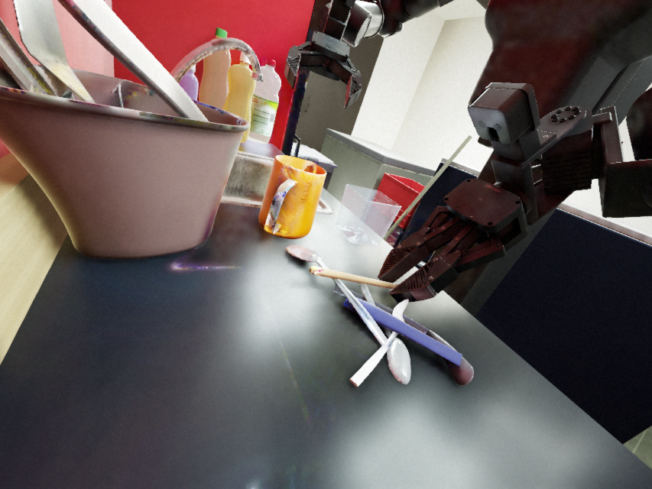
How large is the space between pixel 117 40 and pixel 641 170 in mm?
395

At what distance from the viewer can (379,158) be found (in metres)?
2.074

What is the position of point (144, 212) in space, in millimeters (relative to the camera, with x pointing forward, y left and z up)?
(224, 154, 27)

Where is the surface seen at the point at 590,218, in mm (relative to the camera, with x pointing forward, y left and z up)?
(973, -961, 92)

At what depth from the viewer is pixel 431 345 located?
0.262m

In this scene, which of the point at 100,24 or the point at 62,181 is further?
the point at 62,181

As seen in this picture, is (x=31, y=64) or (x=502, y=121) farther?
(x=502, y=121)

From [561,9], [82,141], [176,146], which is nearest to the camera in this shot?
[82,141]

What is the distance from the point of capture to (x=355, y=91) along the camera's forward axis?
524 mm

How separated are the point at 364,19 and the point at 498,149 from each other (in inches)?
21.73

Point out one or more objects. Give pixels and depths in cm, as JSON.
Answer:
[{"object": "slim utensil", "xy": [458, 373], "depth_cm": 24.8}, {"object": "clear box", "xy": [364, 224], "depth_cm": 43.3}, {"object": "thin wooden rod", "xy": [358, 280], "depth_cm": 31.3}, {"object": "dark blue utensil", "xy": [384, 322], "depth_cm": 27.7}, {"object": "orange mug", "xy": [296, 218], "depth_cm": 37.1}]

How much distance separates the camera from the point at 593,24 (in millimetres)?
394

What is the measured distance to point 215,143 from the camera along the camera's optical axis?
0.237 meters

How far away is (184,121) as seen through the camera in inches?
7.71

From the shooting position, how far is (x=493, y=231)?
28.6 cm

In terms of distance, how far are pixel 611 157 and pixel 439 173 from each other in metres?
1.274

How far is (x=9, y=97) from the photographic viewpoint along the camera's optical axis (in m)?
0.124

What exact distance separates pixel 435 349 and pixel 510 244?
0.153 meters
